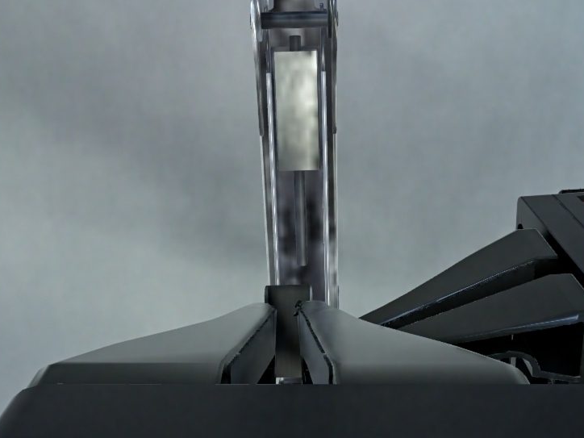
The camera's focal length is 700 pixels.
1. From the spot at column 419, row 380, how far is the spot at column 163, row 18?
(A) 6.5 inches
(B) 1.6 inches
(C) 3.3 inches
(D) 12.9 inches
A
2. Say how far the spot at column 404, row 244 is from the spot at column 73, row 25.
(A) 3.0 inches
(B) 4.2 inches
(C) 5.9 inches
C
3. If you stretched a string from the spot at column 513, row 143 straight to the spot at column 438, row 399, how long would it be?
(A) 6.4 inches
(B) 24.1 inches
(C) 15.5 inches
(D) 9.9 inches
D
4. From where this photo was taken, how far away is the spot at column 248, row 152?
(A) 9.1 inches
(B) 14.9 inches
A
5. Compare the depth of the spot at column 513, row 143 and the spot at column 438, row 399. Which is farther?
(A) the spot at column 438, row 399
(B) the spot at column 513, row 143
B
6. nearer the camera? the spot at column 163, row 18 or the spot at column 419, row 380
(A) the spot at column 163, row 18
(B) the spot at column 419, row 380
B
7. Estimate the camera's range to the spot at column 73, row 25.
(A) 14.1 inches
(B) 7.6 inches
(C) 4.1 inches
B
